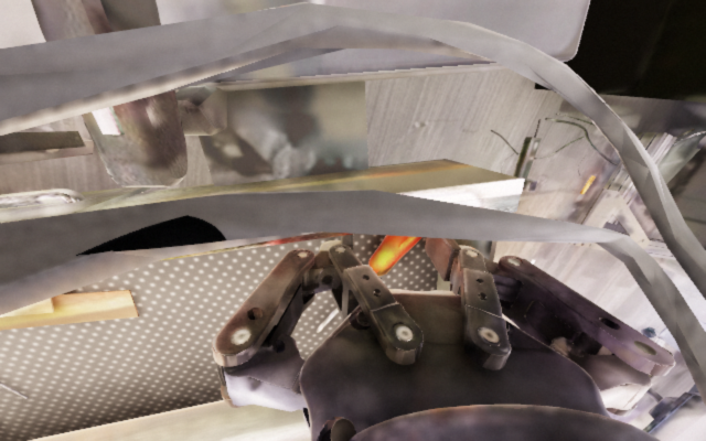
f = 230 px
viewer distance to the point at x=66, y=196	12.5 centimetres
closer to camera (the point at x=612, y=396 vs the point at x=209, y=357)	the point at x=612, y=396
the point at x=269, y=223/the point at x=585, y=227 closer to camera	the point at x=269, y=223
measured depth of the point at x=633, y=181	6.2 centimetres
the point at x=416, y=333 distance to camera	6.8 centimetres
